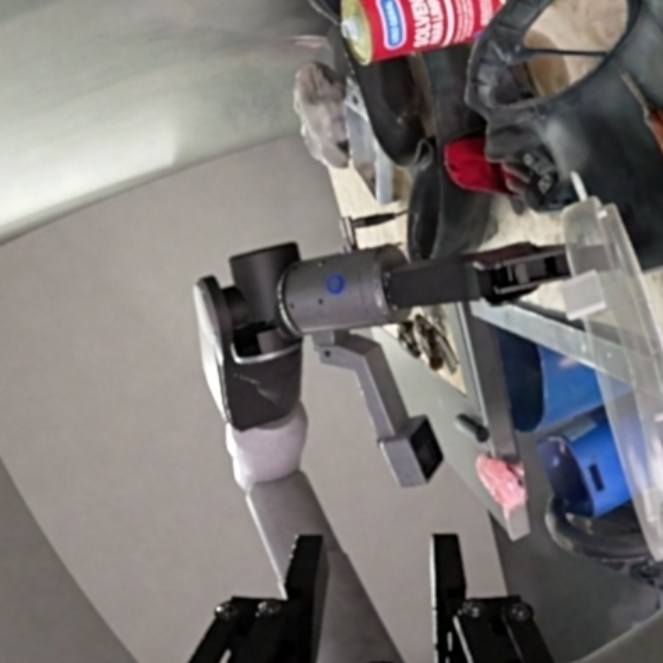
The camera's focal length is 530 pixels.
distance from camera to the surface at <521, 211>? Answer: 0.660 m from the camera.
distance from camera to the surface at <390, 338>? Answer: 1.770 m from the camera.
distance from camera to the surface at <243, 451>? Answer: 0.571 m from the camera.
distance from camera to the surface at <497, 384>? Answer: 1.023 m from the camera.
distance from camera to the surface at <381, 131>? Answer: 0.868 m from the camera.
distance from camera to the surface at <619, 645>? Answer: 0.346 m from the camera.
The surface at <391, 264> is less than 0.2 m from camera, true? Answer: No
